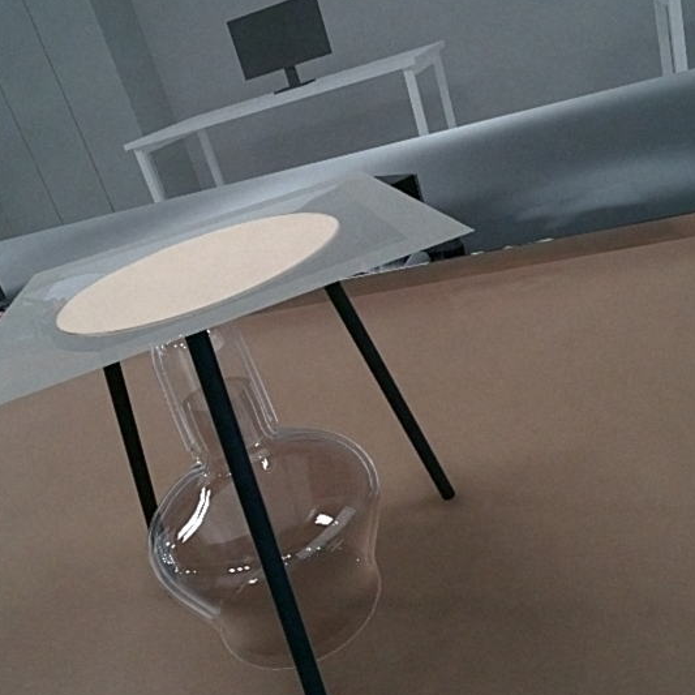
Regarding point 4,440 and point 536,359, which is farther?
point 4,440

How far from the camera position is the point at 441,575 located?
24.6 cm

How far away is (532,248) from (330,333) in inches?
5.73

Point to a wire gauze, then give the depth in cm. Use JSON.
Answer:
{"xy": [128, 280], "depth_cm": 21.6}

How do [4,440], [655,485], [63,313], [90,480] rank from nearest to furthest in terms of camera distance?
[63,313]
[655,485]
[90,480]
[4,440]

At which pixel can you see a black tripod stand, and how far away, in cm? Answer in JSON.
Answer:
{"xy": [265, 547], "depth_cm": 17.7}

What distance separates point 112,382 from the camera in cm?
23.1

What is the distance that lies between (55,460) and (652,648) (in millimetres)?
341

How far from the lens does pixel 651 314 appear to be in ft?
1.22

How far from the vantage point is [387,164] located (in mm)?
1097

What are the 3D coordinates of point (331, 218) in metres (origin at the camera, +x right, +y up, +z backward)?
(-0.005, 0.038, -0.212)

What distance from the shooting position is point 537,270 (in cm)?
46.1

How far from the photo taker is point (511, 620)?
221mm

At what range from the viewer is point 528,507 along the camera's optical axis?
0.869 feet

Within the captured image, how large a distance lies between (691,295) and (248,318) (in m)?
0.30

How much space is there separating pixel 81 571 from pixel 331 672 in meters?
0.14

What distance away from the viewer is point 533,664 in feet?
0.67

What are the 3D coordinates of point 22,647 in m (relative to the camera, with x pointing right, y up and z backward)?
(-0.124, -0.115, -0.277)

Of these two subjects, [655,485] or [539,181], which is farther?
[539,181]
